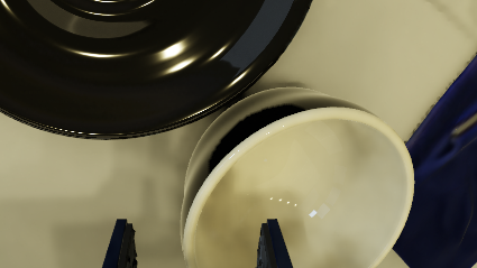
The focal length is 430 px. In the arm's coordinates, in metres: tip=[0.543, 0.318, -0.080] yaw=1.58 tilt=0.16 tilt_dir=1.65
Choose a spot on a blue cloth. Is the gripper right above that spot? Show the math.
Blue cloth: at (471, 157)
Going straight down, the gripper lands at: (194, 238)
Offset right in the picture ≈ 0.194 m
Offset up in the picture ≈ -0.013 m (measured parallel to the ground, though from here the point appears above the landing spot)
Picture right, in the arm's axes = (cos(yaw), sin(yaw)) = (cos(1.58), sin(1.58)) = (-0.009, 1.000)
Picture up, in the arm's axes = (-sin(yaw), cos(yaw)) = (-1.000, -0.009)
Move = offset right × picture right + offset up × picture up = 0.194 × (-0.009, 1.000) + (-0.013) × (-1.000, -0.009) = (0.011, 0.194) m
Target = tip + move = (0.543, 0.318) + (0.011, 0.194) = (0.554, 0.512) m
Length of the move = √(0.011² + 0.194²) = 0.194 m
Lined up (within 0.02 m)? 0.194 ≥ 0.02, so no
